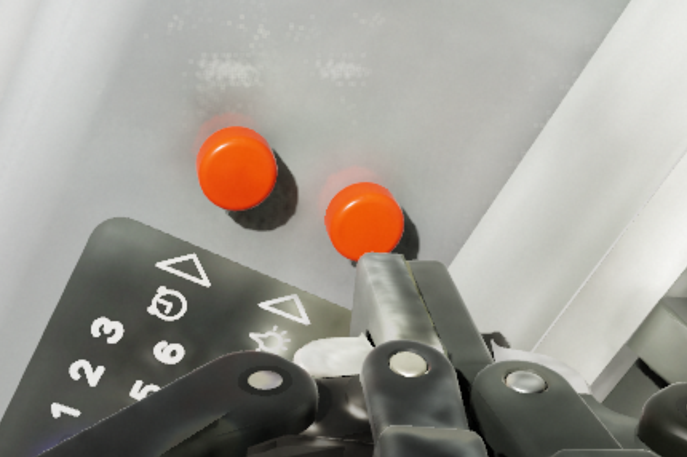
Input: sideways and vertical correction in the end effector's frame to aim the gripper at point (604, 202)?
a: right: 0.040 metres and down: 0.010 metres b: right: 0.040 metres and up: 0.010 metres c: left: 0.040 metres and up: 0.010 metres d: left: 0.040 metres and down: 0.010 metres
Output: b: right: 0.040 metres and up: 0.010 metres
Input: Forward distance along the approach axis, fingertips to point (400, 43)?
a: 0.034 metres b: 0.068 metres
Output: a: 0.034 metres
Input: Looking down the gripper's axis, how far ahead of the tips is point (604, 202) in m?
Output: 0.023 metres
